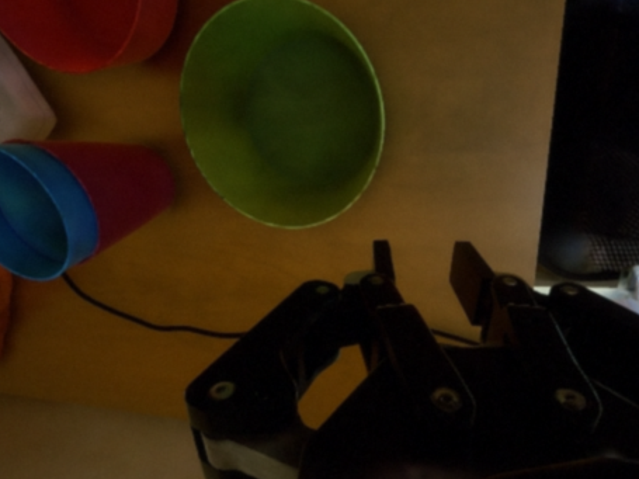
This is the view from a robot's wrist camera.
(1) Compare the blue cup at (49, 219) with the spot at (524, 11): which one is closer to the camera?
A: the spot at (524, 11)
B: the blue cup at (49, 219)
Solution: A
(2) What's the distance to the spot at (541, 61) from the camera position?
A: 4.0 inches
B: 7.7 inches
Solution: B
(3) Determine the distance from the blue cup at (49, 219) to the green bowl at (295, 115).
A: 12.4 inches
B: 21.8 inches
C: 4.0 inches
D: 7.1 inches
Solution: D
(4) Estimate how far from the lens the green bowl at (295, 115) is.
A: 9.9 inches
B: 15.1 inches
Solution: A
